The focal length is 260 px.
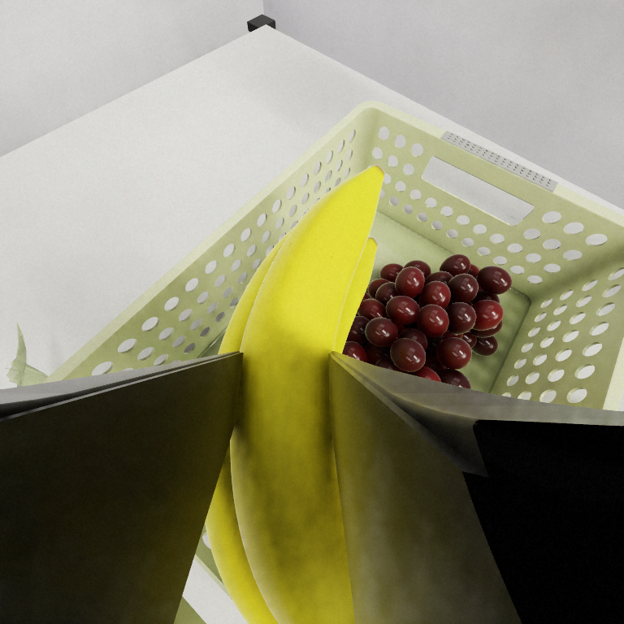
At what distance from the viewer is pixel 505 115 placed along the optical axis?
1.044 ft

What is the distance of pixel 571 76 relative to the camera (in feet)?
0.866

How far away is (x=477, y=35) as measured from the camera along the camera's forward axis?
0.286 metres

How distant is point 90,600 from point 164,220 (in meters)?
0.278

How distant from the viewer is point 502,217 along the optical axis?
0.265m

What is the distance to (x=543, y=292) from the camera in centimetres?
21.1

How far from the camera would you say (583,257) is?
0.178 meters

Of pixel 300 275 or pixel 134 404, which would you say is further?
pixel 300 275

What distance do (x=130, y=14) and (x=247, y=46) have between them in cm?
14.1

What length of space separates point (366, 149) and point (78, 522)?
25.8 centimetres

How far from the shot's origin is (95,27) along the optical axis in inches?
11.58

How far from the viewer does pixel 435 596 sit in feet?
0.056

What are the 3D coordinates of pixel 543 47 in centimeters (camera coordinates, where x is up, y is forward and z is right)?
(26.9, 26.3, 23.6)

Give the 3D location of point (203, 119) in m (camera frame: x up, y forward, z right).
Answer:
(0.229, 0.308, -0.129)

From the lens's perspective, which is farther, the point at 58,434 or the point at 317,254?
the point at 317,254

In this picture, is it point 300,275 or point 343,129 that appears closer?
point 300,275

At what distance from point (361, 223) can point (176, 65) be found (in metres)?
0.480

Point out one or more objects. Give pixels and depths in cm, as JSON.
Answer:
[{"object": "light green plastic basket", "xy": [606, 386], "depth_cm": 12.0}]
